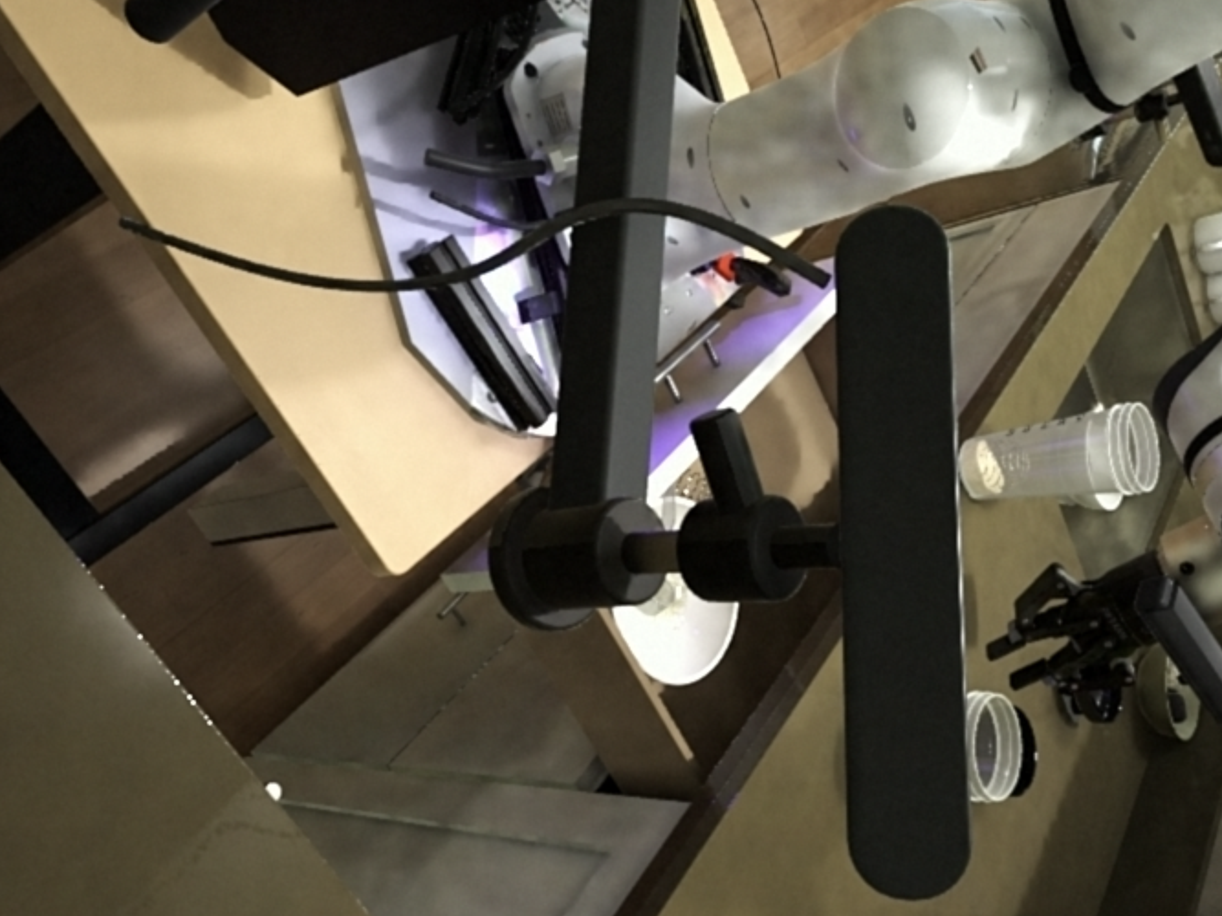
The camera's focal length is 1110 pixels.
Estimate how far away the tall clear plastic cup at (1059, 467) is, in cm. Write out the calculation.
Actual size ≈ 7.8 cm
Edges: (1052, 421), (1065, 496)
Size in the image = √((1065 − 1052)² + (496 − 421)²) = 76 px
Distance from the camera = focal length × actual size ÷ size in the image = 1110 × 7.8 ÷ 76 = 113.9 cm
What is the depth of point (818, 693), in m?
0.969
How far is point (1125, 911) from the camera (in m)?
1.371
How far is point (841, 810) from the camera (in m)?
0.982
